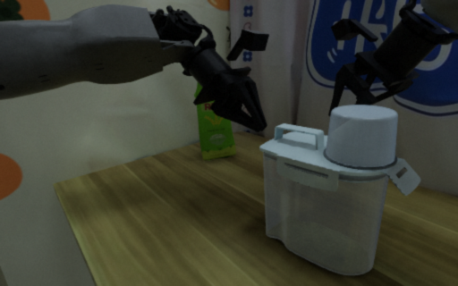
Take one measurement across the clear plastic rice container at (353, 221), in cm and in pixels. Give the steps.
Physical size ≈ 15.8 cm
Edges: (264, 206), (380, 227)
Size in the image = √((380 - 264)² + (227 - 206)²) = 118 px
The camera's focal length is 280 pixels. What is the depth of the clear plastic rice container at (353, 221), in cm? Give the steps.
Distance = focal length · physical size / size in the image = 280 · 15.8 / 118 = 37.5 cm
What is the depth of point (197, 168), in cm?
72.9
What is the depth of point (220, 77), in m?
0.42
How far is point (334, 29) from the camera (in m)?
0.45
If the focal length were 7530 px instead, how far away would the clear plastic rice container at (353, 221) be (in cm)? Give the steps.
Distance = focal length · physical size / size in the image = 7530 · 15.8 / 118 = 1008.3 cm
